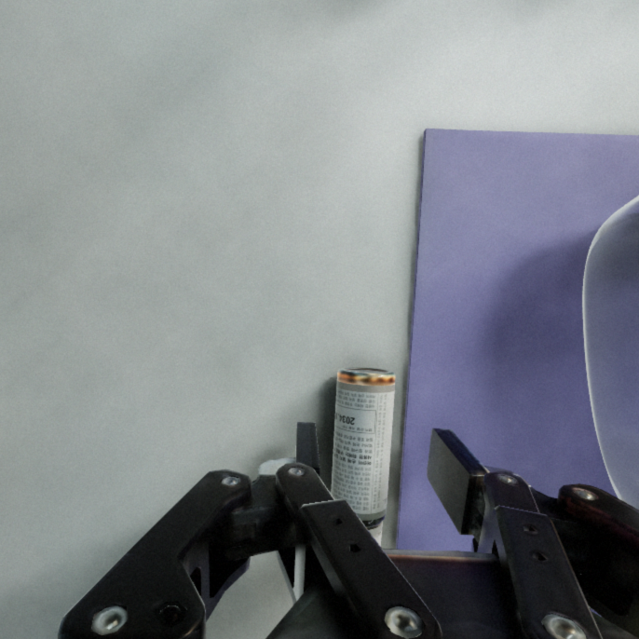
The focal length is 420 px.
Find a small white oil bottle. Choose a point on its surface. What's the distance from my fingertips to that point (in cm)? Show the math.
Where the fingertips would meet: at (371, 447), depth ≈ 16.9 cm
Small white oil bottle: at (350, 470), depth ≈ 16.9 cm
Forward = object depth - fingertip depth = 16.9 - 16.9 = 0.0 cm
Right of the fingertips ≈ -0.8 cm
Down from the fingertips ≈ 1.0 cm
Straight-line distance = √(forward² + right² + down²) = √(0.0² + (-0.8)² + 1.0²) = 1.3 cm
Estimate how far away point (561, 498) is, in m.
0.12
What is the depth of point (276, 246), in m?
0.18
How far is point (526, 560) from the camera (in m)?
0.08
